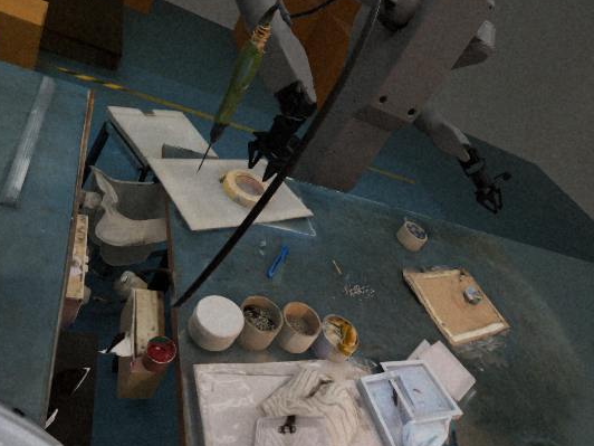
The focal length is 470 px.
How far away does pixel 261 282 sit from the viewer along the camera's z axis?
1.035 meters

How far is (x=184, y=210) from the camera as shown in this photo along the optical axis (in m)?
1.059

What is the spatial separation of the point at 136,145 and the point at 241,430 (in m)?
1.135

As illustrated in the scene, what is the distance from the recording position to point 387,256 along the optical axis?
1.374m

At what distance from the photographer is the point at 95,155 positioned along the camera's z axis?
5.831 feet

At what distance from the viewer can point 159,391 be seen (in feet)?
5.271

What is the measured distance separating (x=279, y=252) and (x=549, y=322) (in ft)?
3.391

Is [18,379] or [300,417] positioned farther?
[300,417]

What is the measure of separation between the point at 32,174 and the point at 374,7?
2.627ft

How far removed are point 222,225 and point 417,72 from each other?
753 mm

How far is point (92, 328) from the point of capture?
1663 mm

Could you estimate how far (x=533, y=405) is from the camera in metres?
1.173

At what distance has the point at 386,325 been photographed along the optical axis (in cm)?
113.0

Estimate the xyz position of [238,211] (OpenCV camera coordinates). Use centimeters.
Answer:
(-14.2, -2.8, 115.5)

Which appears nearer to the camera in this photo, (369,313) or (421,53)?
(369,313)

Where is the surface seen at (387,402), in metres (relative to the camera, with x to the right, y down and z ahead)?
(0.175, 0.343, 0.904)

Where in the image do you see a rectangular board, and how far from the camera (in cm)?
[448,292], 137.5 cm

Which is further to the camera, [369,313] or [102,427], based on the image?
[102,427]
